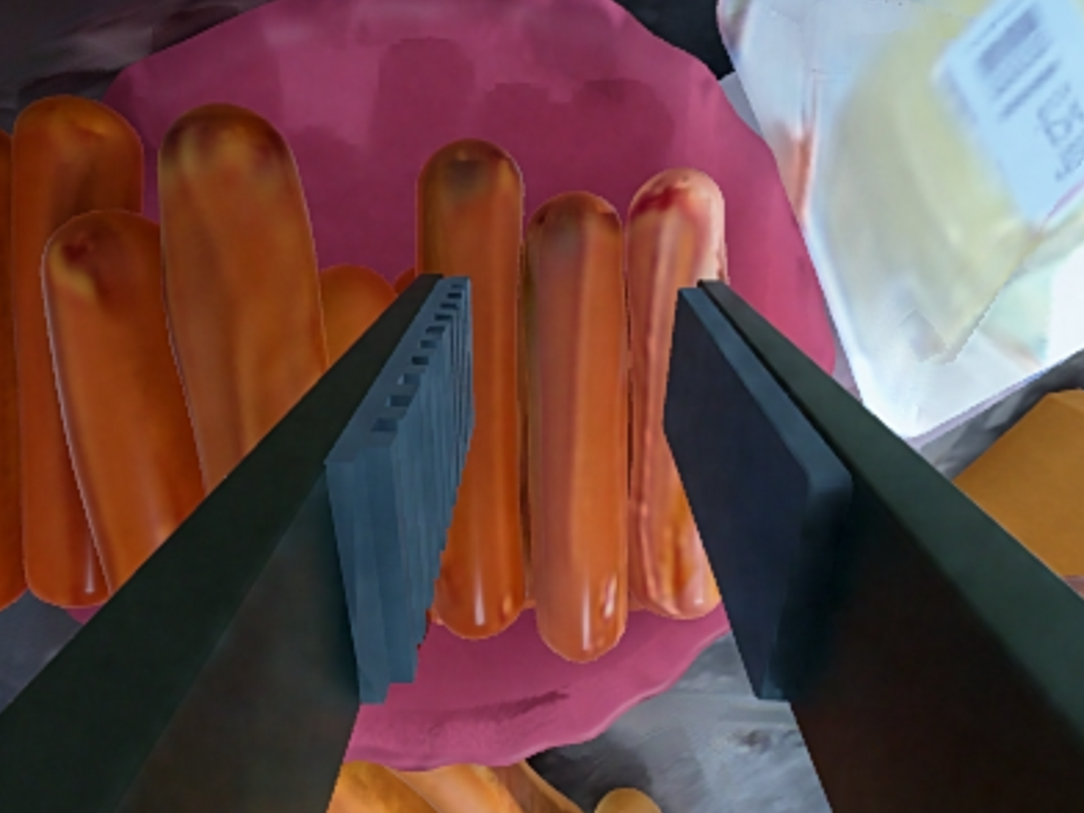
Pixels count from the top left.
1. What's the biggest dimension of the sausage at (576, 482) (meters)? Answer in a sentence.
Taking its longest dimension, the sausage at (576, 482) measures about 0.114 m.
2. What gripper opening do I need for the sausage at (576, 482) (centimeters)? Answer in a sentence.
Measured across, the sausage at (576, 482) comes to 2.4 cm.
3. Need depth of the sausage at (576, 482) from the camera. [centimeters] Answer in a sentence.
The depth of the sausage at (576, 482) is 13.5 cm.
